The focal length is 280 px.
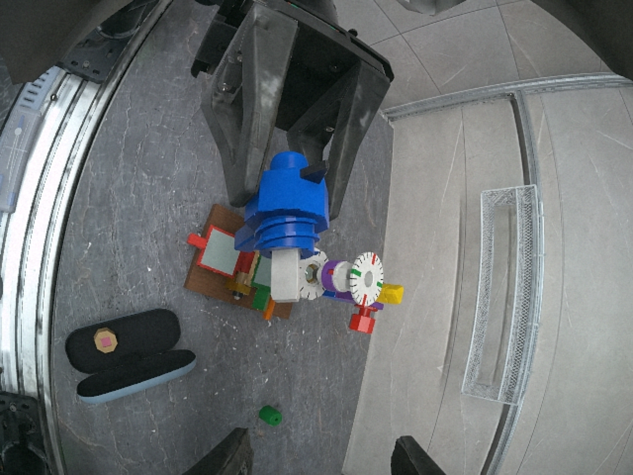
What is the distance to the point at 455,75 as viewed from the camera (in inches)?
25.05

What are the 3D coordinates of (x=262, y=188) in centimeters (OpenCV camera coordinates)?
(-1.8, -1.7, 9.5)

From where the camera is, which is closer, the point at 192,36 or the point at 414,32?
the point at 192,36

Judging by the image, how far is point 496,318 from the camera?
55.0 centimetres

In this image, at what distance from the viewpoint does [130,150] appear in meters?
0.313

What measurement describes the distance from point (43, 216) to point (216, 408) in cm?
39.0

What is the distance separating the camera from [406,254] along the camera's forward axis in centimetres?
75.3

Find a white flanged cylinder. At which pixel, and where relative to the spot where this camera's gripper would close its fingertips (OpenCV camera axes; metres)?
(358,281), offset (0.039, -0.028, 0.196)

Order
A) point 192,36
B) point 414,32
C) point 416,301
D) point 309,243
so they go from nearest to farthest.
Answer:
point 309,243
point 192,36
point 414,32
point 416,301

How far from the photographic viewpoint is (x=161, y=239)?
13.84 inches

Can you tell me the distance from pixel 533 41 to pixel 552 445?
939mm

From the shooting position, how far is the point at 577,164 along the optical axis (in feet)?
1.511

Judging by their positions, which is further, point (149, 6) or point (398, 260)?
point (398, 260)

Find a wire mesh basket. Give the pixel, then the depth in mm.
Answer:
(485, 197), 545 mm

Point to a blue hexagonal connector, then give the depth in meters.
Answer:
(291, 184), 0.094 meters

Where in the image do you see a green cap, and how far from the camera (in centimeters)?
[274,420], 44.3 centimeters

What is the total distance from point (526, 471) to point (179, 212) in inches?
35.31

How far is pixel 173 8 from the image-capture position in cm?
32.5

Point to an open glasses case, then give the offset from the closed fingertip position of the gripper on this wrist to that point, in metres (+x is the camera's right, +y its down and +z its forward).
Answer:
(146, 332), offset (-0.234, 0.059, 0.248)

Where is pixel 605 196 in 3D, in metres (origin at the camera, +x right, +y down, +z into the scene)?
(0.660, -0.094, 0.399)

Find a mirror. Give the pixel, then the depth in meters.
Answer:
[214,247], 0.379 meters

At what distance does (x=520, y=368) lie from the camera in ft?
1.478

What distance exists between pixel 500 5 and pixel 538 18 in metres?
0.099
